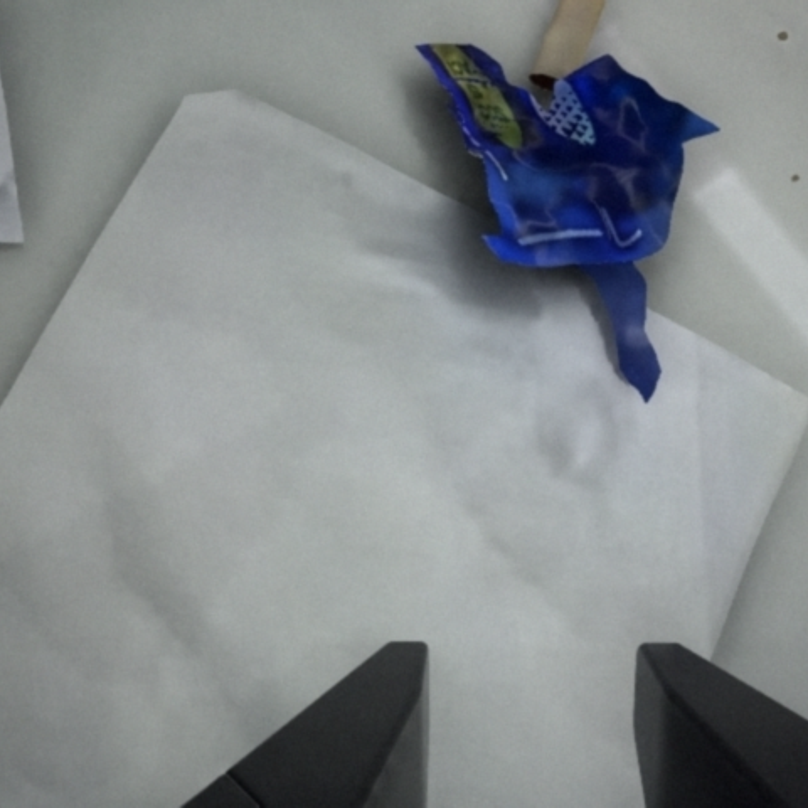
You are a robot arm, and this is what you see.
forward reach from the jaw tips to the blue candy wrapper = 8.7 centimetres
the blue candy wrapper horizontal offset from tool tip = right 2.0 centimetres
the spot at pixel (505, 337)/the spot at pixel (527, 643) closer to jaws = the spot at pixel (527, 643)
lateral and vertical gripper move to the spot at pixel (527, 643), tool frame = right 0.3 centimetres; down 2.1 centimetres
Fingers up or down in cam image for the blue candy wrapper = up
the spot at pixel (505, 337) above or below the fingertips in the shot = above
